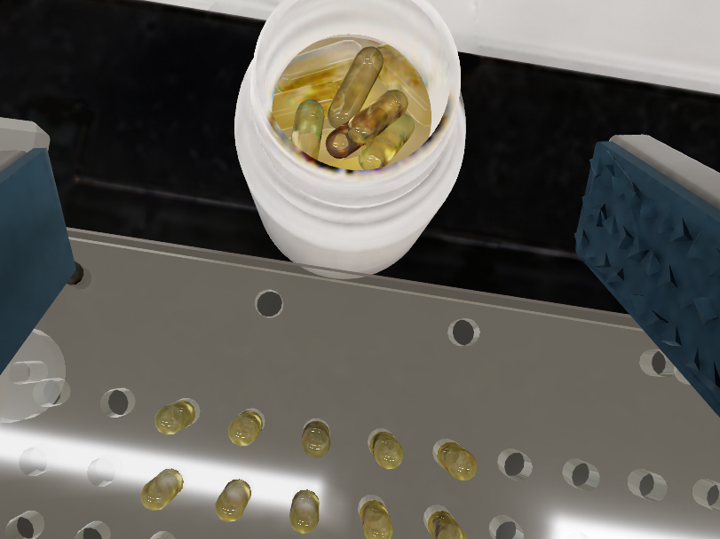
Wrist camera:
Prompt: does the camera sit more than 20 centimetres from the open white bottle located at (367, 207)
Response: No

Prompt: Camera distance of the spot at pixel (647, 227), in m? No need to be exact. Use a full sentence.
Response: The spot at pixel (647, 227) has a depth from the camera of 0.08 metres.

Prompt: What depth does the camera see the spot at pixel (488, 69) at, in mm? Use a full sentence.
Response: The spot at pixel (488, 69) appears at a camera distance of 191 millimetres.

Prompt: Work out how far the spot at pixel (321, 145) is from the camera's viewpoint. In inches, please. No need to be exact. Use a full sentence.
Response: The spot at pixel (321, 145) appears at a camera distance of 5 inches.

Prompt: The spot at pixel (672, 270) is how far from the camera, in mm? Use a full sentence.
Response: The distance from the camera to the spot at pixel (672, 270) is 75 millimetres.

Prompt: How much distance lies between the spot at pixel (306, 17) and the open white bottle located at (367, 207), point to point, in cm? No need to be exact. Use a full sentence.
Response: The actual distance between the spot at pixel (306, 17) and the open white bottle located at (367, 207) is close to 4 centimetres.

